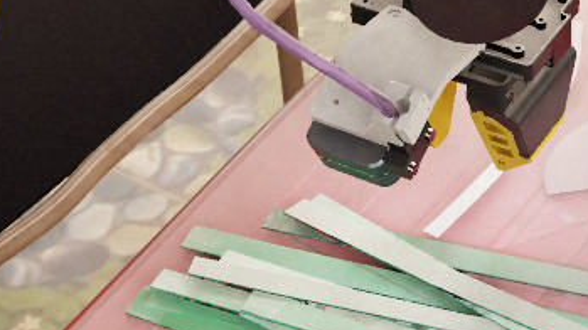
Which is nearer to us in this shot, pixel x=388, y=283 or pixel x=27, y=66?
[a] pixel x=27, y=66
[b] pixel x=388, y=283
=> b
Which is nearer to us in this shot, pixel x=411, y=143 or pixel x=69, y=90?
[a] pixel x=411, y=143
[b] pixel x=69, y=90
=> a
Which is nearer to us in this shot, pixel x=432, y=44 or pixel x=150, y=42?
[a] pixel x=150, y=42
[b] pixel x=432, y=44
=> b
